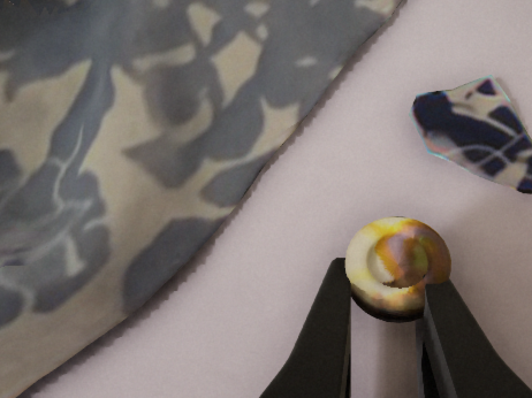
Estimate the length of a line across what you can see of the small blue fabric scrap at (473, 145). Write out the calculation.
True size: about 1.9 cm
Edge pixels: (449, 161), (519, 118)
Apparent size = sqrt((519 - 449)^2 + (161 - 118)^2) = 82 px
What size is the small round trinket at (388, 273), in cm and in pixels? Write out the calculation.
True size: about 1.8 cm
Edge pixels: (363, 311), (424, 223)
Apparent size = sqrt((424 - 363)^2 + (311 - 223)^2) = 107 px
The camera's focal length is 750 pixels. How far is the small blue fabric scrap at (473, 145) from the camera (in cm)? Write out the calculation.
Depth = focal length * true size / apparent size = 750 * 1.9 / 82 = 17.4 cm
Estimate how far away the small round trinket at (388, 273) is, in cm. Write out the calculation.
Depth = focal length * true size / apparent size = 750 * 1.8 / 107 = 12.6 cm
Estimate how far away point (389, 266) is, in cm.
12.7
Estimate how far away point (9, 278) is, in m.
0.134
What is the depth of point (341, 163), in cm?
16.5
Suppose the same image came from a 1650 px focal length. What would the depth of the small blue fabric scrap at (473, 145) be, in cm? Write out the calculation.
Depth = focal length * true size / apparent size = 1650 * 1.9 / 82 = 38.2 cm
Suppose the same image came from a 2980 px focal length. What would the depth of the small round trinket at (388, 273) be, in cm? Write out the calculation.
Depth = focal length * true size / apparent size = 2980 * 1.8 / 107 = 50.1 cm
